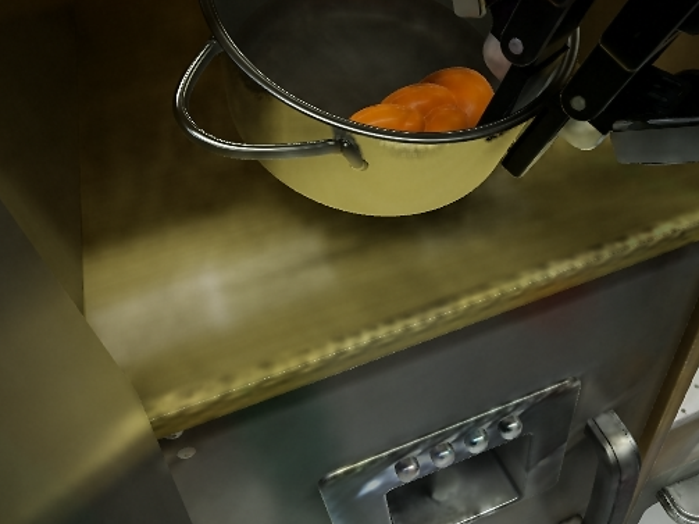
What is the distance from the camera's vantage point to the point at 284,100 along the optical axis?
0.18 metres

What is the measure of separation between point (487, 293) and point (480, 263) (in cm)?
1.5

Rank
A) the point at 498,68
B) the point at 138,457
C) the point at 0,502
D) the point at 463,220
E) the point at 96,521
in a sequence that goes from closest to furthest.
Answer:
the point at 0,502 → the point at 96,521 → the point at 138,457 → the point at 498,68 → the point at 463,220

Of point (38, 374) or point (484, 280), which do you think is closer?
point (38, 374)

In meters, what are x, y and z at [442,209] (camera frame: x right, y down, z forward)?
(0.039, -0.022, 0.261)

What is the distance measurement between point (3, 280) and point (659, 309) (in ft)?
0.87

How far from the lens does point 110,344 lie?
236mm

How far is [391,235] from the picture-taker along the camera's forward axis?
0.26m

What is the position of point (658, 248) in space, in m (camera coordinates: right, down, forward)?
(0.120, -0.005, 0.239)

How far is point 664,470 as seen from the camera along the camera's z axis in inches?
17.49

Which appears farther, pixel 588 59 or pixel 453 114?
pixel 453 114

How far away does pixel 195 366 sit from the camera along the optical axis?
0.734 feet

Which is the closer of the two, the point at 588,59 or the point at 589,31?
the point at 588,59

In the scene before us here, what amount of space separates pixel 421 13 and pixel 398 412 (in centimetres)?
17.8

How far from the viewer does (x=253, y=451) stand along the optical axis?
0.25m

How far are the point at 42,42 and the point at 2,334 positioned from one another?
0.934ft

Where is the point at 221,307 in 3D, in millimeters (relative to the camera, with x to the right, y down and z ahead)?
(-48, 17, 241)

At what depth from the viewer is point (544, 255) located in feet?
0.77

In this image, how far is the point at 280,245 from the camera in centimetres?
26.0

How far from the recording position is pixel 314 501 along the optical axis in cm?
29.9

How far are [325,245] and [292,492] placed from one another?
116 millimetres

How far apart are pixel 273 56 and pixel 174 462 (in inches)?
6.62

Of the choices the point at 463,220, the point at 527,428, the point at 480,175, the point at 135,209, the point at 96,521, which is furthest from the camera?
the point at 527,428
